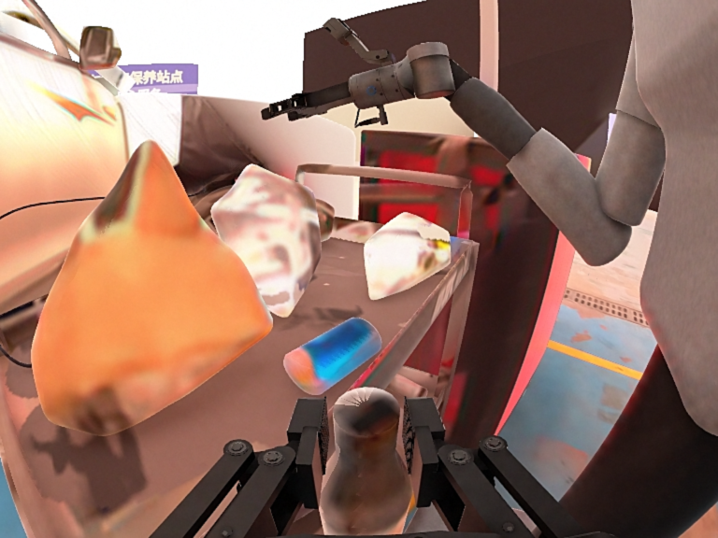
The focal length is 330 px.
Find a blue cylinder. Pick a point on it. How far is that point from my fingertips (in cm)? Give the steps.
Where the fingertips would meet: pixel (365, 413), depth ≈ 9.9 cm
Blue cylinder: pixel (303, 366), depth ≈ 24.3 cm
Ahead = object depth − fingertip depth = 24.3 − 9.9 = 14.4 cm
Right of the fingertips ≈ -4.4 cm
Down from the fingertips ≈ 2.8 cm
Straight-line distance = √(ahead² + right² + down²) = √(14.4² + (-4.4)² + 2.8²) = 15.3 cm
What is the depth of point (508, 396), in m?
0.647
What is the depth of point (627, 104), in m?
0.261
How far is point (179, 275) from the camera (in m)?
0.210
